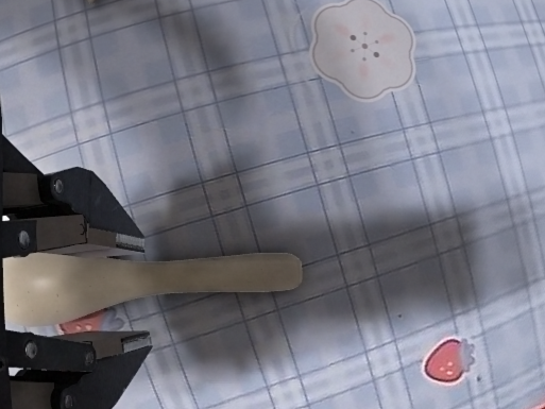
Q: Is the spot at <139, 132> still farther away than 3 inches along the line the tool tip is pointing? (yes/no)
A: No
Q: On the wrist camera, does the arm need to shift up or down to be pointed dead at the spot at <139, 132>?
A: Go up to aim at the spot at <139, 132>.
